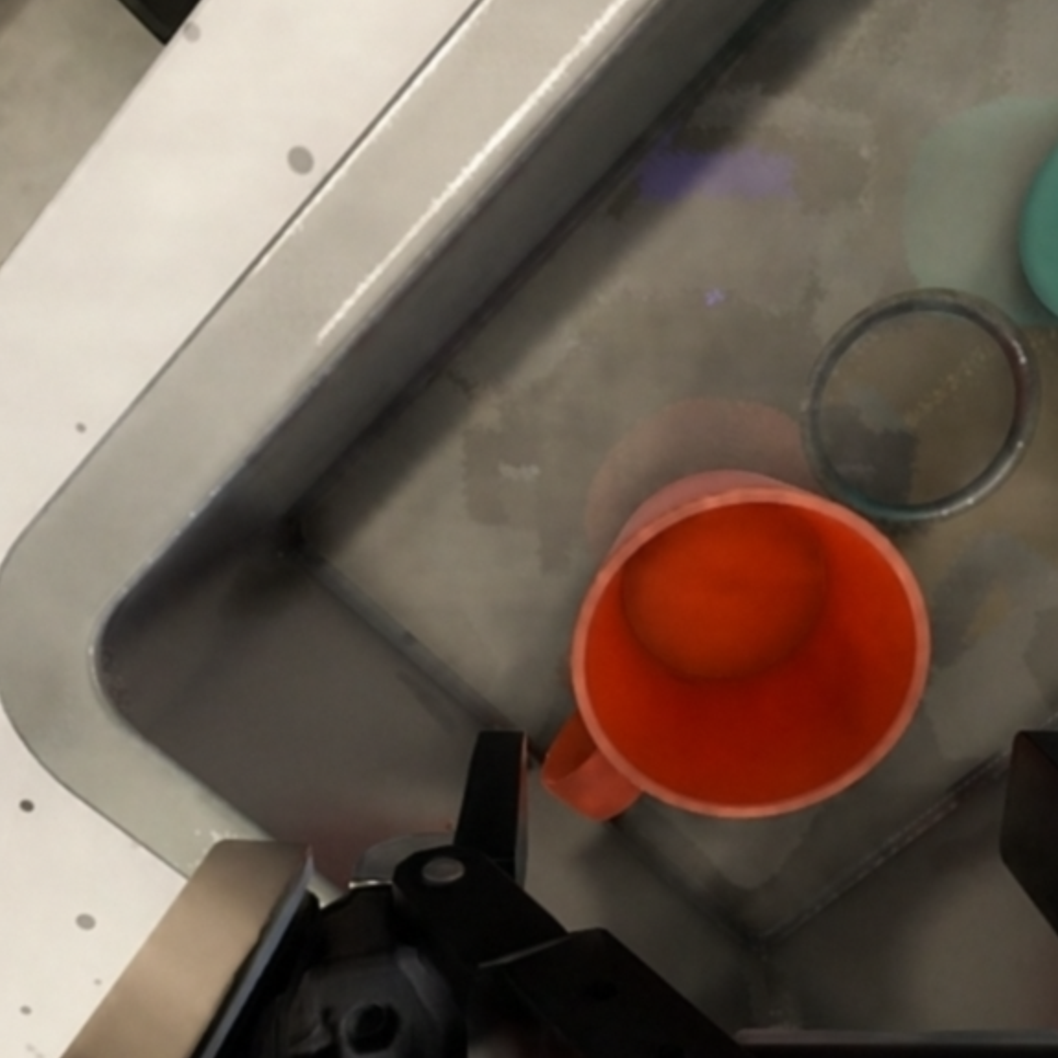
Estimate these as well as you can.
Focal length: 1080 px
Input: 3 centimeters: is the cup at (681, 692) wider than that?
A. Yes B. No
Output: A. Yes
